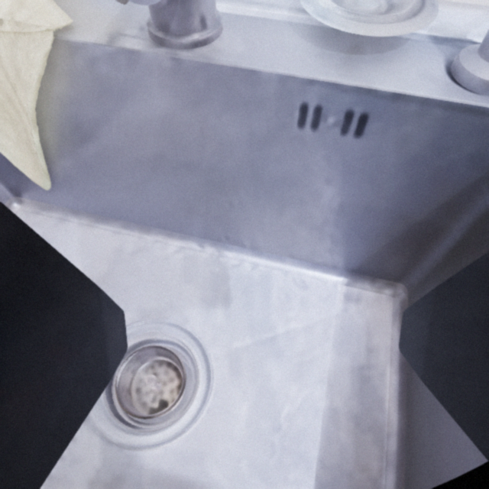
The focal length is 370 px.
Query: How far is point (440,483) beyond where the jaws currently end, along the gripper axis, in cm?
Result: 9.5
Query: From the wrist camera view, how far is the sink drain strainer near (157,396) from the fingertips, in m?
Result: 0.318
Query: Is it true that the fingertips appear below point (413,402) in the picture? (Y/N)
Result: N
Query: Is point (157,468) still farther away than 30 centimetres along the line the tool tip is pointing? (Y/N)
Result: N
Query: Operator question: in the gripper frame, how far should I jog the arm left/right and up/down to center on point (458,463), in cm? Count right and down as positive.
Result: 12.2, 13.7
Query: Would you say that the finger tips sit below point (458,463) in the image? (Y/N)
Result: N
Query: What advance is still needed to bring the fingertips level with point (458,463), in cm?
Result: 8.8
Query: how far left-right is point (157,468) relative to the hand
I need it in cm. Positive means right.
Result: -7.6
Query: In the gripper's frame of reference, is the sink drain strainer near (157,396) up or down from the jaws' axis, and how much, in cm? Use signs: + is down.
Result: 20.0
